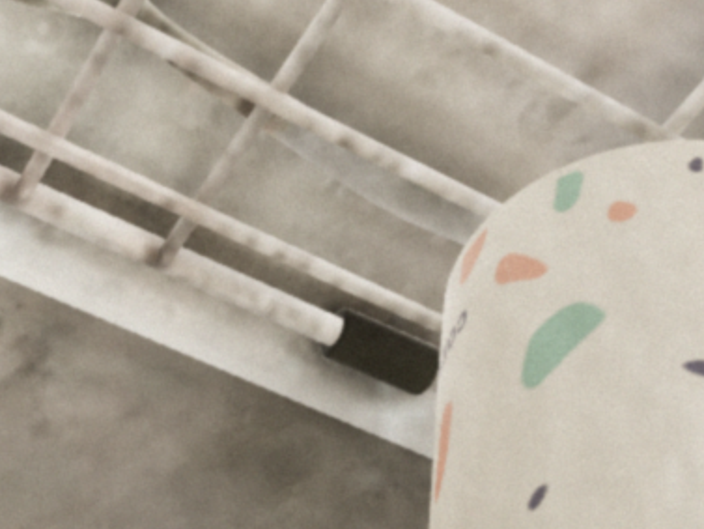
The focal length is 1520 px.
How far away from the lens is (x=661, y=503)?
0.143 m

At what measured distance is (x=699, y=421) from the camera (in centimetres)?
14.9

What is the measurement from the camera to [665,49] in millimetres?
261

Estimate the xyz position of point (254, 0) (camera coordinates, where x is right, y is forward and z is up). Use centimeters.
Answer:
(-1.6, 25.7, 4.4)

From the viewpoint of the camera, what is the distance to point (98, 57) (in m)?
0.239

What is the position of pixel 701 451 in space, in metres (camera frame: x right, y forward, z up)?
(0.034, 0.146, -0.018)

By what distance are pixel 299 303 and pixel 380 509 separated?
0.142ft

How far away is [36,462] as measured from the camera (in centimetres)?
25.5

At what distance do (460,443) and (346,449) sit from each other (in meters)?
0.117

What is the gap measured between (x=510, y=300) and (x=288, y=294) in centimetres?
11.1

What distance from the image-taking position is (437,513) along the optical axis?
0.174m

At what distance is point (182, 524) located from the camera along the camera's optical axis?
0.864 feet

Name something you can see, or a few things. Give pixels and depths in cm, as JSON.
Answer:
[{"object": "sink grid", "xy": [409, 369], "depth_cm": 28.5}]

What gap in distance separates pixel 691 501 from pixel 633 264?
37 mm

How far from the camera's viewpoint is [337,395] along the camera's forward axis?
0.290m
